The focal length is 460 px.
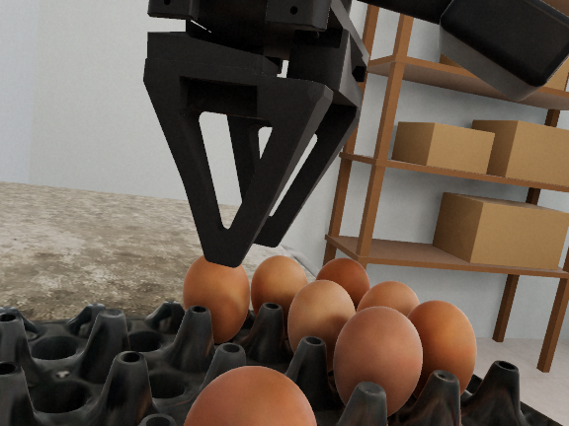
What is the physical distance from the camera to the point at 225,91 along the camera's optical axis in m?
0.17

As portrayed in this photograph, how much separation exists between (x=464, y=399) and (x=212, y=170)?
1.87 metres

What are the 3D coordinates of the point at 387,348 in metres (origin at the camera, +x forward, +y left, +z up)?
(0.204, -0.045, -0.059)

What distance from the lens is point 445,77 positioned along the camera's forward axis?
1.96 metres

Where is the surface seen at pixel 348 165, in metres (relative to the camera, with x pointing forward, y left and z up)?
(2.157, -0.295, 0.222)

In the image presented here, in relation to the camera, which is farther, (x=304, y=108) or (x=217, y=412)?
(x=304, y=108)

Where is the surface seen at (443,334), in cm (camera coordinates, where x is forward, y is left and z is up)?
(23.0, -7.8, -6.0)

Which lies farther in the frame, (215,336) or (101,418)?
(215,336)

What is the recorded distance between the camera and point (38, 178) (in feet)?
6.11

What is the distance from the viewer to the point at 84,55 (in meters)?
1.82

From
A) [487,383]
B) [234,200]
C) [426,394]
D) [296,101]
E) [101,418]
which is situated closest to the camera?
[296,101]

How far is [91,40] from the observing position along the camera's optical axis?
1.82 m

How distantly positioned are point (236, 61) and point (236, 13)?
0.03 meters

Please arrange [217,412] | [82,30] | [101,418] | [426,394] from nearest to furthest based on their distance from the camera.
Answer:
[217,412], [101,418], [426,394], [82,30]

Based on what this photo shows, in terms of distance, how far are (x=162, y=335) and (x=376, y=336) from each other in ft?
0.42

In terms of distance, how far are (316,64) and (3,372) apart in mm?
160

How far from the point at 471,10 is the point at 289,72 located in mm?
64

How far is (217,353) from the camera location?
0.20 meters

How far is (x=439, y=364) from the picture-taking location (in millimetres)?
229

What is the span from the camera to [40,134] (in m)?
1.83

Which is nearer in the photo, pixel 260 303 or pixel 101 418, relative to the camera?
pixel 101 418

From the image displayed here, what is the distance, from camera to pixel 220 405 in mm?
130

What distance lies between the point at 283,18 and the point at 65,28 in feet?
6.43
